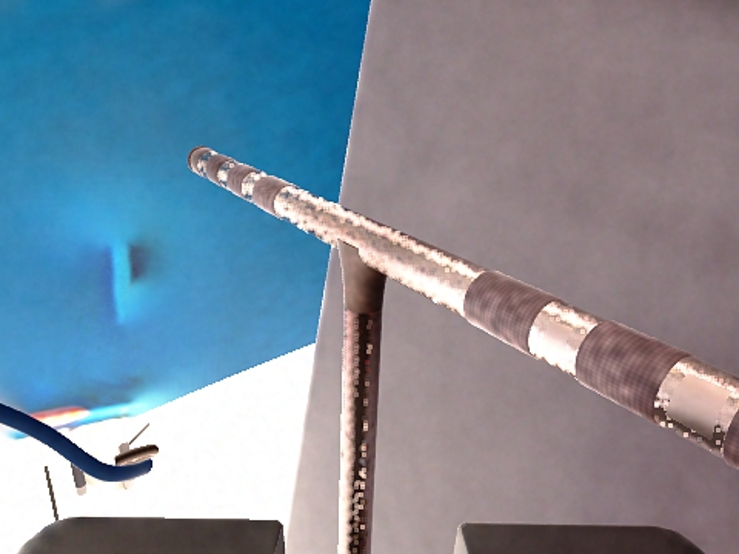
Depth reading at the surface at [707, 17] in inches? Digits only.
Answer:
3.8
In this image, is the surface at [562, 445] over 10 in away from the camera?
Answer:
No
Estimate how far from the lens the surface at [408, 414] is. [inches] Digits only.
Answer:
7.6
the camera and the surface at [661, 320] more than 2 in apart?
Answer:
Yes
